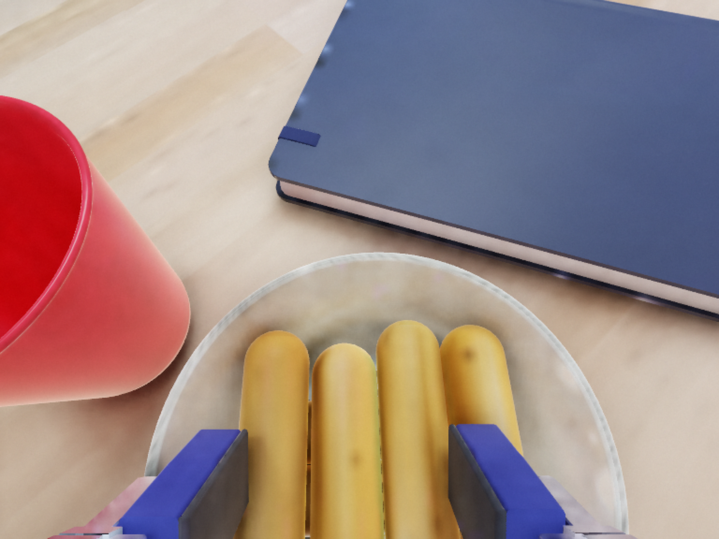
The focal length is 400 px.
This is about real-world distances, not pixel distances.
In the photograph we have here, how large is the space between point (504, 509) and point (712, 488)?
0.125 metres

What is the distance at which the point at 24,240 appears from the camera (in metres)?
0.138

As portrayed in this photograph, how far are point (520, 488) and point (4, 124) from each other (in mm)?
147

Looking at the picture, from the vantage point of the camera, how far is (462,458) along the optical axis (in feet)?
0.277

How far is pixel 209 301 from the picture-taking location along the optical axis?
165mm

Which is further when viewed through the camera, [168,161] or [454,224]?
[168,161]

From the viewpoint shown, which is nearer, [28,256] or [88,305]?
[88,305]

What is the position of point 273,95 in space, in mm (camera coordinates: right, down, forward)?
(-44, -89, 206)

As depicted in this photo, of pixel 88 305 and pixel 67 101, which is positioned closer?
pixel 88 305

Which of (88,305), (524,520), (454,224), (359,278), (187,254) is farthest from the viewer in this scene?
(187,254)

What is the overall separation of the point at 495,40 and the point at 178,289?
17.7 centimetres

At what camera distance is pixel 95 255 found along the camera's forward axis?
3.54 inches

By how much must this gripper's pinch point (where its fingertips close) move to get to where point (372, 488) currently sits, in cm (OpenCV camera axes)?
(0.6, 0.8, 0.2)

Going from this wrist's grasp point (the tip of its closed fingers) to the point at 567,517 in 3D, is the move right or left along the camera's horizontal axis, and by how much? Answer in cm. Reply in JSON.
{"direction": "right", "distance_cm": 3.7}

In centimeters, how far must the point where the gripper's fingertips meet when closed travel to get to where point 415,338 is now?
3.6

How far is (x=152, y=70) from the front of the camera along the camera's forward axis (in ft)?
0.706

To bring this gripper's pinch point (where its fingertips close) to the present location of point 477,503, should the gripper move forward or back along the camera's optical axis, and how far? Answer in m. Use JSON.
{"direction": "back", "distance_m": 0.025}

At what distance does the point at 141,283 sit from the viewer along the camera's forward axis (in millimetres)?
113

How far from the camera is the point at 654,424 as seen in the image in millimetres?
143

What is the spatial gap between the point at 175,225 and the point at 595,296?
0.591ft

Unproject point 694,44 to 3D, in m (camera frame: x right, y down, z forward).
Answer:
(0.152, -0.102, 0.183)

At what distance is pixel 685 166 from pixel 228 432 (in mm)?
189

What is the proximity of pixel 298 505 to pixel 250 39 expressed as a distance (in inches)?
8.90

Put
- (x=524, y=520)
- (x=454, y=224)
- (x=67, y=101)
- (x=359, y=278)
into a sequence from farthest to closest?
(x=67, y=101)
(x=454, y=224)
(x=359, y=278)
(x=524, y=520)

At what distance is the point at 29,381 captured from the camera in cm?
9.1

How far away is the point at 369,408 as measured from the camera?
0.108 meters

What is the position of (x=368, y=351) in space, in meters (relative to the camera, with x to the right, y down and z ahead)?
(0.003, 0.030, 0.148)
